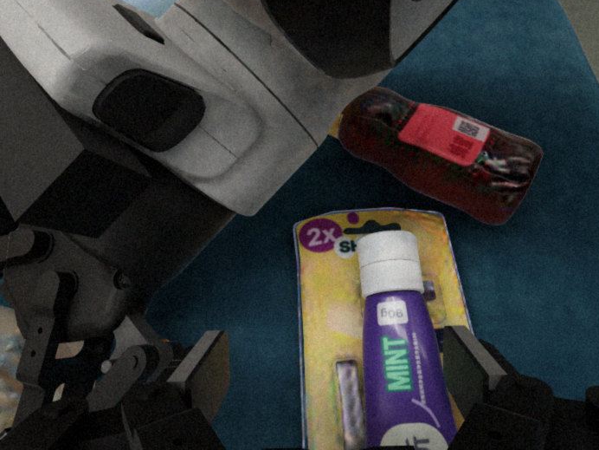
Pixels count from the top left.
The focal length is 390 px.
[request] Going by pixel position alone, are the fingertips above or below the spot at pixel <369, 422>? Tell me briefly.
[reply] The fingertips appear above the spot at pixel <369, 422> in the camera image.
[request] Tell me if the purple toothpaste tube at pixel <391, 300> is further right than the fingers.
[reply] yes
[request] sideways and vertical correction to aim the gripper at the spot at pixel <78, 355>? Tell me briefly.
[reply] Just 4.7 inches to the left and 0.8 inches down.
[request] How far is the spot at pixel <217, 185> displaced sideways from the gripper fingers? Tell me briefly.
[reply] It comes to 1.8 inches to the left.
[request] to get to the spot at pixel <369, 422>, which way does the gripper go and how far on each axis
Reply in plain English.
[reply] Approximately 0.6 inches to the right, 1.9 inches down and 1.2 inches forward.
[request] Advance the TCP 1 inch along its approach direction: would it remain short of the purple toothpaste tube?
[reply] yes
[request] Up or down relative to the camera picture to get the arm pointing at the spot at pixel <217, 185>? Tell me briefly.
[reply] Should be up.
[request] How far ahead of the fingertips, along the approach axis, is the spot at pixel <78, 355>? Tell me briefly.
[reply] I'd say 1.5 inches.
